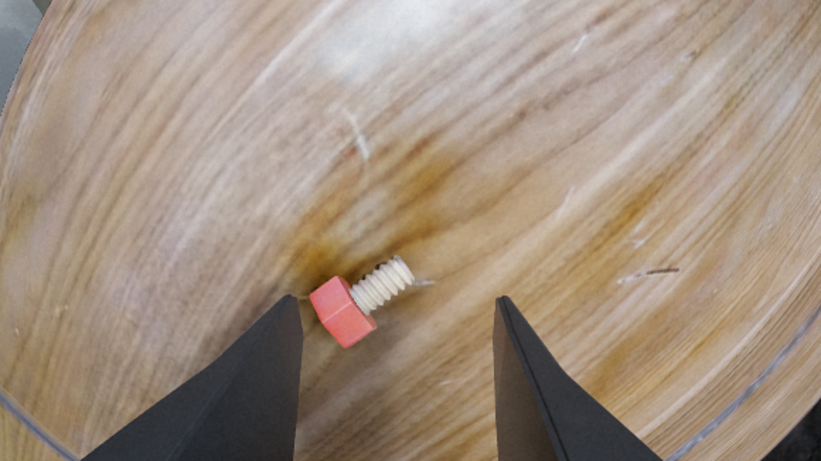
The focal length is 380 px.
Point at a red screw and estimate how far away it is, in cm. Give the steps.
Position in the image: (354, 320)
Opposite edges: (323, 325), (406, 266)
Size in the image = √((406 - 323)² + (325 - 266)²) = 102 px
Actual size ≈ 3.3 cm
Depth = focal length × actual size / size in the image = 380 × 3.3 / 102 = 12.3 cm
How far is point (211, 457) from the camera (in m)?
0.045
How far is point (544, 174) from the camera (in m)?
0.130
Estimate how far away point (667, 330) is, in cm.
17.5
